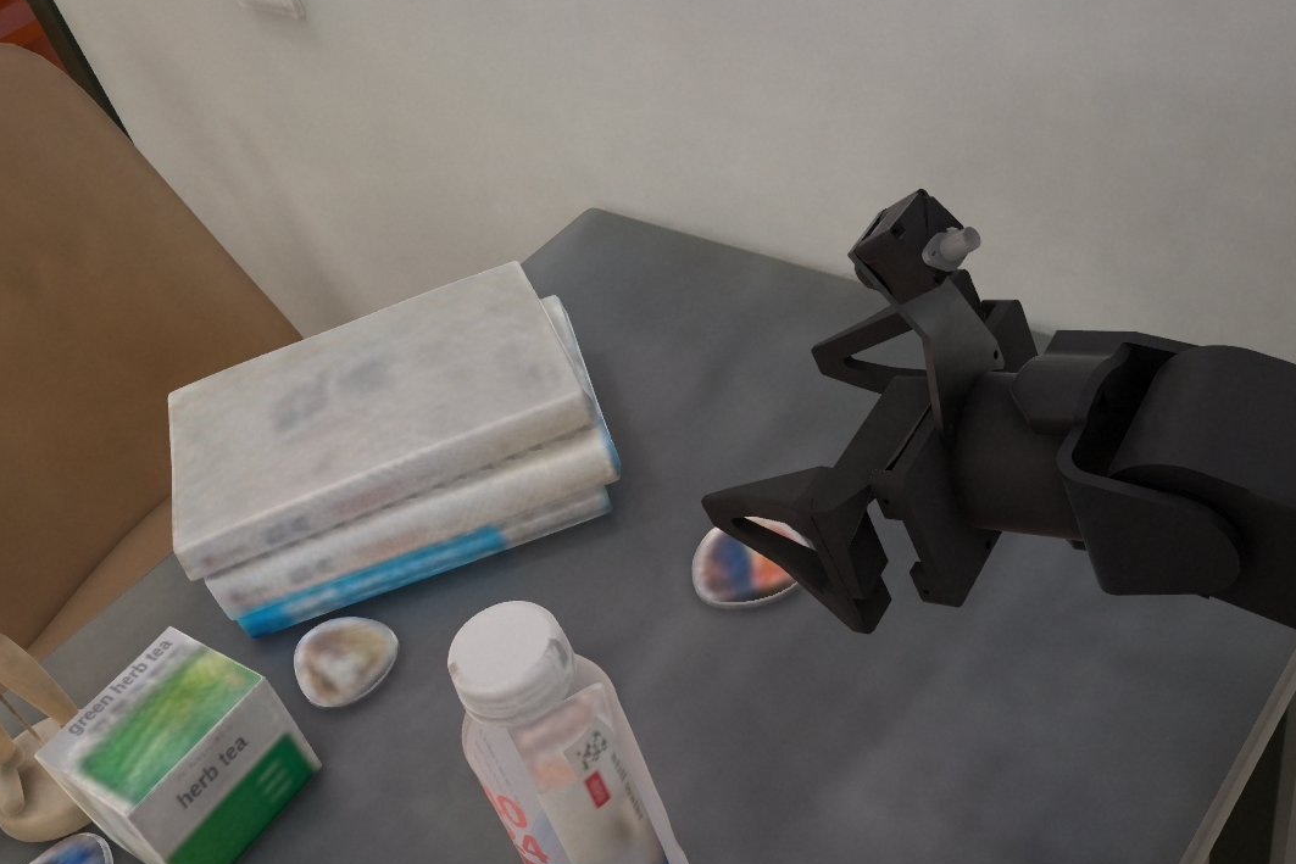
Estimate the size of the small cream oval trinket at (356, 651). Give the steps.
Actual size ≈ 5.6 cm
Edges: (301, 689), (391, 629)
Size in pixels = √((391 − 301)² + (689 − 629)²) = 108 px
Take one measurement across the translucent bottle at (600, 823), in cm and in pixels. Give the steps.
Actual size ≈ 5.6 cm
Edges: (525, 863), (658, 793)
Size in pixels = √((658 − 525)² + (863 − 793)²) = 150 px
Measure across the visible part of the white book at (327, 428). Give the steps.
Actual size ≈ 23.2 cm
Edges: (172, 490), (559, 336)
Size in pixels = √((559 − 172)² + (490 − 336)²) = 417 px
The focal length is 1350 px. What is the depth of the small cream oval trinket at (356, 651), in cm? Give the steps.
Depth = focal length × actual size / size in pixels = 1350 × 5.6 / 108 = 70.0 cm
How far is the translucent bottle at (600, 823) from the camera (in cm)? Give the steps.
Depth = focal length × actual size / size in pixels = 1350 × 5.6 / 150 = 50.4 cm
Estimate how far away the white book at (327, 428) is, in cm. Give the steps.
Depth = focal length × actual size / size in pixels = 1350 × 23.2 / 417 = 75.1 cm
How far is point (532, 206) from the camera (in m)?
1.110
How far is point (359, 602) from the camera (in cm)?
77.0
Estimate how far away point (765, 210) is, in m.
0.929
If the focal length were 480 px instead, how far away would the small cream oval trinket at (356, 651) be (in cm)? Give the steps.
Depth = focal length × actual size / size in pixels = 480 × 5.6 / 108 = 24.9 cm
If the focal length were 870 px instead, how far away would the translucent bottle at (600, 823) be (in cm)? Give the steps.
Depth = focal length × actual size / size in pixels = 870 × 5.6 / 150 = 32.5 cm
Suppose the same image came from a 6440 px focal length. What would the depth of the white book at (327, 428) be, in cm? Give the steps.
Depth = focal length × actual size / size in pixels = 6440 × 23.2 / 417 = 358.3 cm
